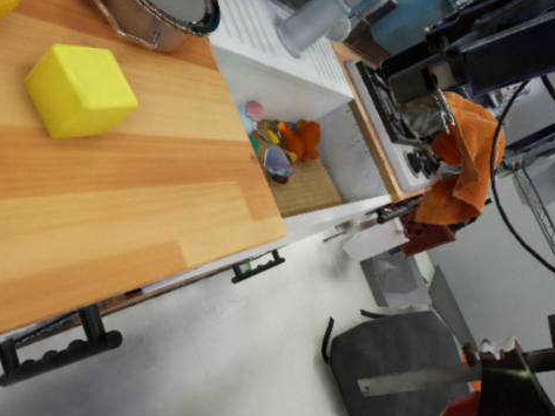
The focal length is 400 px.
> From this vantage point, how far off is pixel (401, 175)? In centimeters, please. Number only.
59.0
> Checking: how far is the orange plush toy at (303, 137) from my camera right now? In centimeters, please. Number only.
54.6
> I'm trying to figure out if the grey faucet lever at (342, 31) or pixel (361, 370) is closer to the camera. Which?
grey faucet lever at (342, 31)
> Looking at this photo, is the yellow cube at (73, 100) farther from the camera than pixel (345, 341)?
No.
